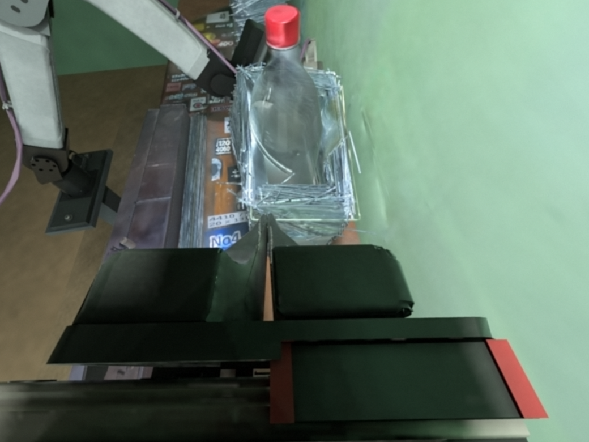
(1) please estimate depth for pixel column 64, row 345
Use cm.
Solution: about 2.6 cm
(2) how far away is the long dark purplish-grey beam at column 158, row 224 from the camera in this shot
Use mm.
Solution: about 387 mm
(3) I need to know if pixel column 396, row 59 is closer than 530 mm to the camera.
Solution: yes
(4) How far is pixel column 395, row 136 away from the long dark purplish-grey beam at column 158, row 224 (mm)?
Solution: about 408 mm
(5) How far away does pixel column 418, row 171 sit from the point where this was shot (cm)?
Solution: about 25.7 cm
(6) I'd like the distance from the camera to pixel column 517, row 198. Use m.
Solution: about 0.164 m
